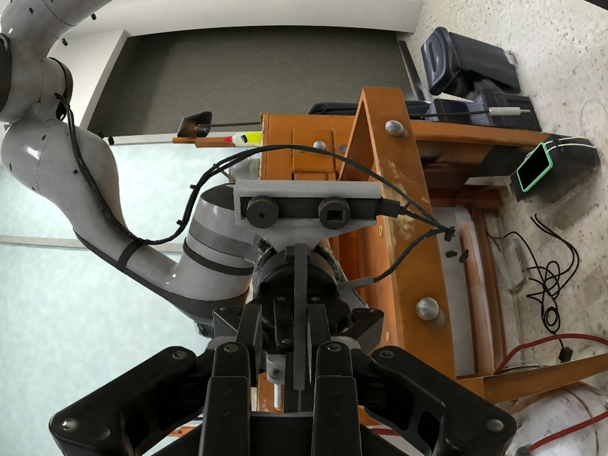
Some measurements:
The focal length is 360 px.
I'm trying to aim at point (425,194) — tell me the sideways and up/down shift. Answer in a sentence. Move 20.8 cm right and 0.9 cm up to align with point (425,194).
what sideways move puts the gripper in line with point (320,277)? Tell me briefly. 2.9 cm right, approximately.
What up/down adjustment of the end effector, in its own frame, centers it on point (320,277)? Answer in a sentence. For the arm to point straight at point (320,277), its up/down shift in gripper coordinates is 2.5 cm down.
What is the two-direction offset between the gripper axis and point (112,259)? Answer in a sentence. The alignment correction needed for point (112,259) in the end effector's frame is 22.3 cm left and 5.8 cm down.
